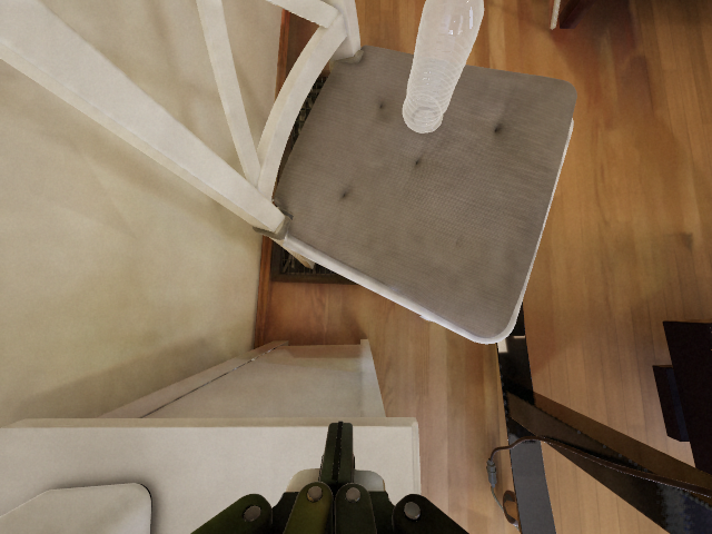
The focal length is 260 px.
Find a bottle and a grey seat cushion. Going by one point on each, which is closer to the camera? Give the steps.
Bottle: pixel (448, 25), depth ~ 25.2 cm
Grey seat cushion: pixel (425, 204), depth ~ 39.1 cm
Depths: 25.2 < 39.1
Answer: bottle
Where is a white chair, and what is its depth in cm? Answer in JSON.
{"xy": [35, 38], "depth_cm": 13.9}
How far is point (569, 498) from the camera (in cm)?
76.2
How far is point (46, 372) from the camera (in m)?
0.279
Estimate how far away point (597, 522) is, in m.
0.752
